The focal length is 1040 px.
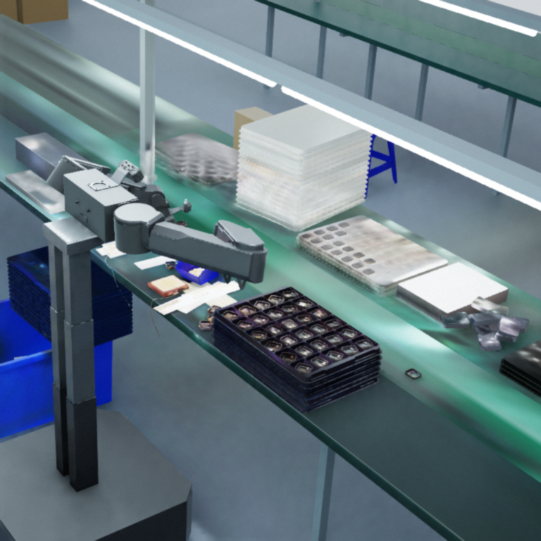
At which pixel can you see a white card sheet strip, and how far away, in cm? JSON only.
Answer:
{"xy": [180, 301], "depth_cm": 347.0}

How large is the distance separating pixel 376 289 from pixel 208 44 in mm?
1180

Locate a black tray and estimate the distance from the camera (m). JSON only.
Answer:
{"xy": [309, 385], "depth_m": 2.928}

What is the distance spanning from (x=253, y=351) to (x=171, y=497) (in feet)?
2.198

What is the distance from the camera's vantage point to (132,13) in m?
3.042

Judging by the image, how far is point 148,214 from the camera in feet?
9.559

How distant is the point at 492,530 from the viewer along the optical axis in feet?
8.452

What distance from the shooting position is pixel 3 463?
3.525 m

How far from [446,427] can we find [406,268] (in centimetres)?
86.9

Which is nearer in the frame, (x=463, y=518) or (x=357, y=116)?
(x=357, y=116)

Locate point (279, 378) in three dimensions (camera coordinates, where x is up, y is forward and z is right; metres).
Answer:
(-0.314, 3.019, 0.026)

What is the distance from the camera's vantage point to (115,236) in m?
2.943

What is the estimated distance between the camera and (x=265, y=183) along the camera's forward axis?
4.040 metres

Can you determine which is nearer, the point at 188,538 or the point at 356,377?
the point at 356,377

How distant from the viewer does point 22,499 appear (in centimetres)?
337.3

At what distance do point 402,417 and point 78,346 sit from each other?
1.001 m

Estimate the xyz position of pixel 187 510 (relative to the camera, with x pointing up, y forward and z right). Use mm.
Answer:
(-793, 3437, -276)

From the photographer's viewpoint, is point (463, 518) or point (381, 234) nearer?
point (463, 518)

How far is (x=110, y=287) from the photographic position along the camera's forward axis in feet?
13.080
